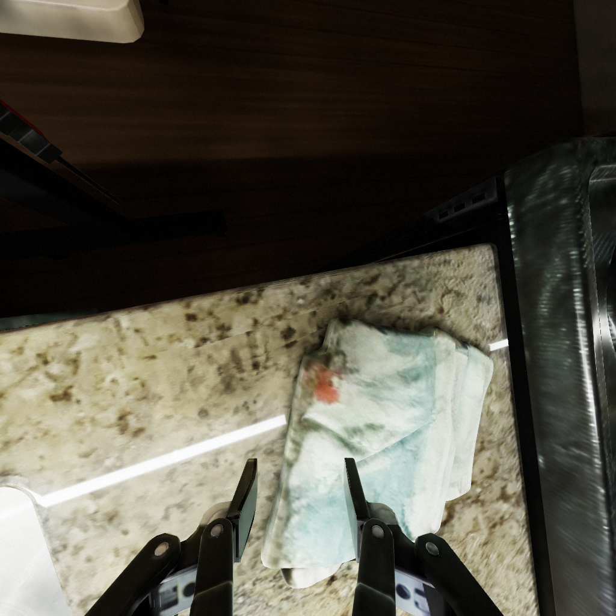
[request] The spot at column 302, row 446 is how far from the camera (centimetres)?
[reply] Roughly 14.7 cm
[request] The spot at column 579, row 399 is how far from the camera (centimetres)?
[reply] Roughly 17.5 cm
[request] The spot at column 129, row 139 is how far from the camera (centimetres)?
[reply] Roughly 84.6 cm
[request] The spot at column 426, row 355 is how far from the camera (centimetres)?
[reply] Roughly 16.6 cm
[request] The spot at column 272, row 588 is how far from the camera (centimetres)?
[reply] Roughly 16.3 cm
